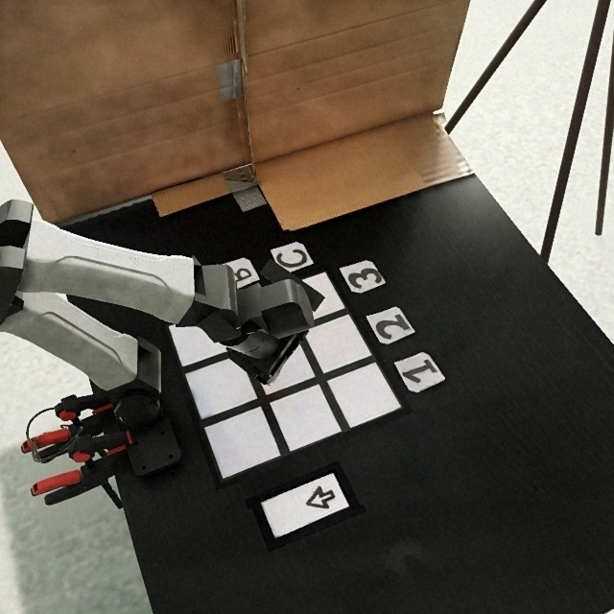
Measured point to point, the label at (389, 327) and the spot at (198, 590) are 49.3 cm apart.
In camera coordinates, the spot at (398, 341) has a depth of 109.4 cm.
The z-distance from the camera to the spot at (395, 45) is 122.4 cm.
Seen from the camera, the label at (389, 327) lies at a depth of 110.8 cm.
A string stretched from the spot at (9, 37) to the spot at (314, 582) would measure 84.5 cm.
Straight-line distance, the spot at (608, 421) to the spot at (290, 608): 53.9 cm.
